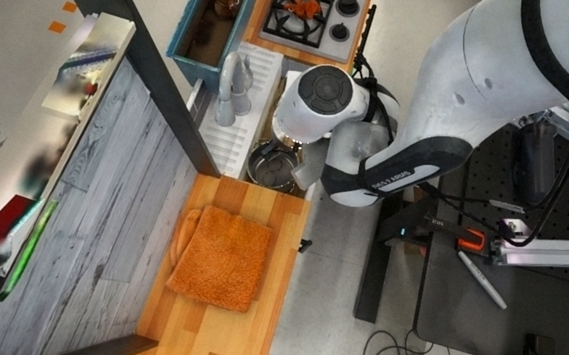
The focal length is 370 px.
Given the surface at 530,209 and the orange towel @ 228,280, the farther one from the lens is the orange towel @ 228,280.
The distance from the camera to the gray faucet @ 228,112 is 26 inches.
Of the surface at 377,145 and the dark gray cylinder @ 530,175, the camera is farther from the dark gray cylinder @ 530,175.
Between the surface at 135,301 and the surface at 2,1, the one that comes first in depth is the surface at 135,301.
